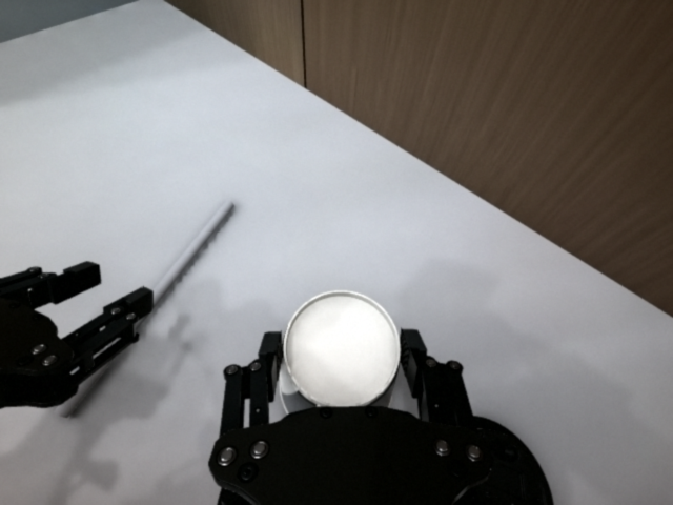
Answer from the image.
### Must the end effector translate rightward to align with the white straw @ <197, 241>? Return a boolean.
false

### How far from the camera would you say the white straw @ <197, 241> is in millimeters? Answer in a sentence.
The white straw @ <197, 241> sits about 292 mm away.

